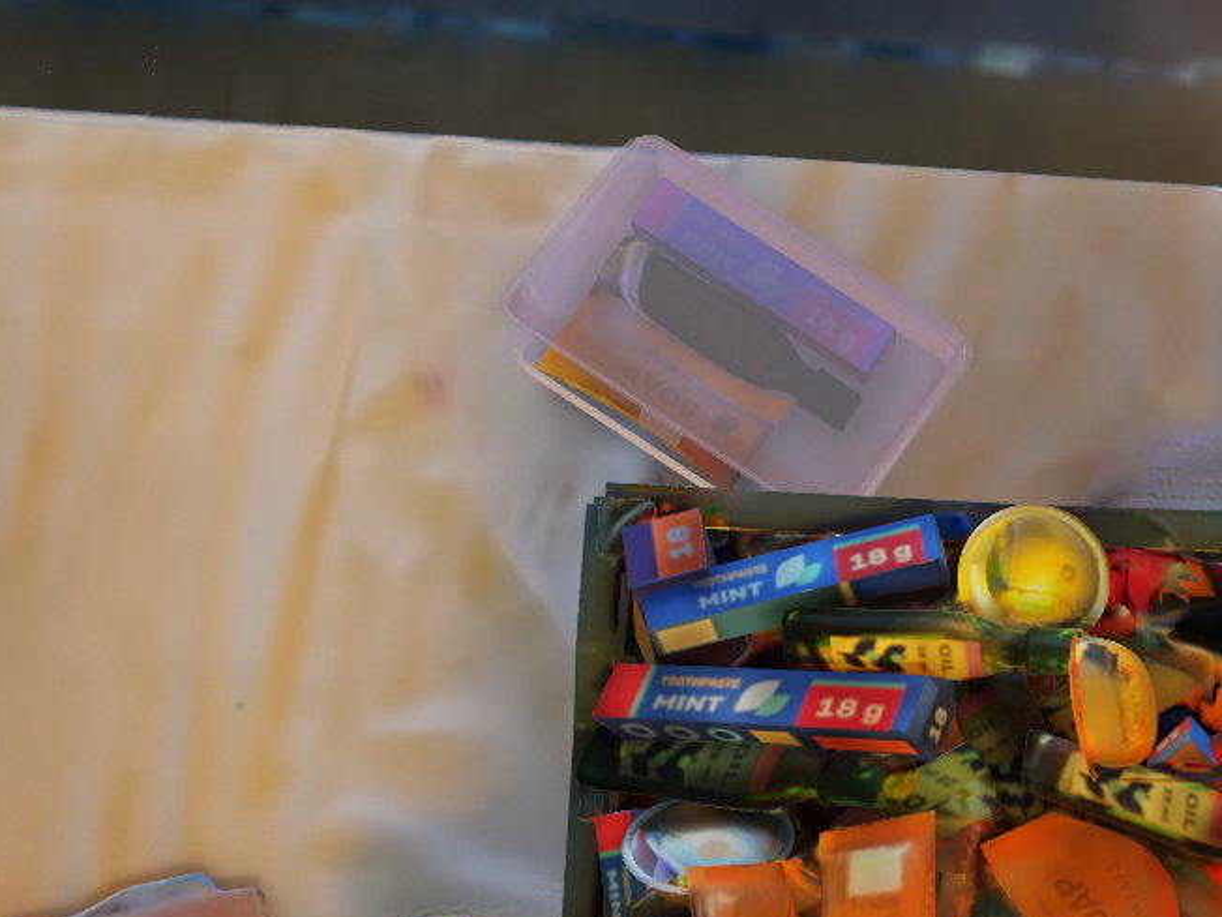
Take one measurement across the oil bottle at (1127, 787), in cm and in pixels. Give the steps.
Actual size ~ 2.2 cm
Edges: (1115, 824), (1135, 765)
Size in the image = sqrt((1135 - 1115)**2 + (824 - 765)**2) = 62 px
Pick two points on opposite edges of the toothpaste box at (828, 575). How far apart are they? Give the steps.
Actual size ~ 11.0 cm
Edges: (646, 622), (942, 546)
Size in the image = sqrt((942 - 646)**2 + (622 - 546)**2) = 306 px
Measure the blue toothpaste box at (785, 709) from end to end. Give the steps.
Actual size ~ 12.9 cm
Edges: (600, 698), (951, 719)
Size in the image = sqrt((951 - 600)**2 + (719 - 698)**2) = 352 px
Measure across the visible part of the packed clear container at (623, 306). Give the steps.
Actual size ~ 16.6 cm
Edges: (553, 229), (901, 454)
Size in the image = sqrt((901 - 553)**2 + (454 - 229)**2) = 414 px
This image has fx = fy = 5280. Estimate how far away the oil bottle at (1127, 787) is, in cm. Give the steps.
Depth = focal length * actual size / size in the image = 5280 * 2.2 / 62 = 187.4 cm
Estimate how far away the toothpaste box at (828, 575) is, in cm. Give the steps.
Depth = focal length * actual size / size in the image = 5280 * 11.0 / 306 = 189.8 cm
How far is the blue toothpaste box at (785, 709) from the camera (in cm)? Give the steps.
Depth = focal length * actual size / size in the image = 5280 * 12.9 / 352 = 193.5 cm
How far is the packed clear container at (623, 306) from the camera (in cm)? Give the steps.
Depth = focal length * actual size / size in the image = 5280 * 16.6 / 414 = 211.7 cm
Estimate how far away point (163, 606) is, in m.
2.173
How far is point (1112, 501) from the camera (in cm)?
215.1
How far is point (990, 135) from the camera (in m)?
2.885
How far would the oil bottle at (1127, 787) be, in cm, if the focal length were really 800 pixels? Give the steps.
Depth = focal length * actual size / size in the image = 800 * 2.2 / 62 = 28.4 cm
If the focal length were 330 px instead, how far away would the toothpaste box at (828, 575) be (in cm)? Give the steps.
Depth = focal length * actual size / size in the image = 330 * 11.0 / 306 = 11.9 cm
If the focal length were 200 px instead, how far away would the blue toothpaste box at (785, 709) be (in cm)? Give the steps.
Depth = focal length * actual size / size in the image = 200 * 12.9 / 352 = 7.3 cm
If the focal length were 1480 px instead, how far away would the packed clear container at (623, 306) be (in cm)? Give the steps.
Depth = focal length * actual size / size in the image = 1480 * 16.6 / 414 = 59.3 cm
